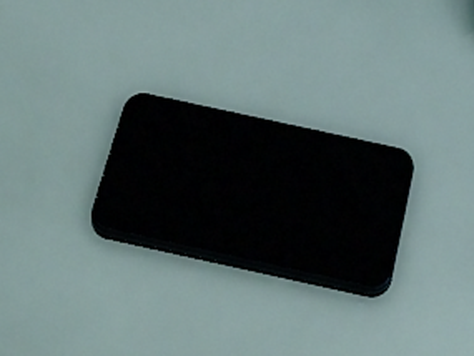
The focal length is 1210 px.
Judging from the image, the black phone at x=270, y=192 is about 0.15 m long.
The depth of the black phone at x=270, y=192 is 0.60 m.
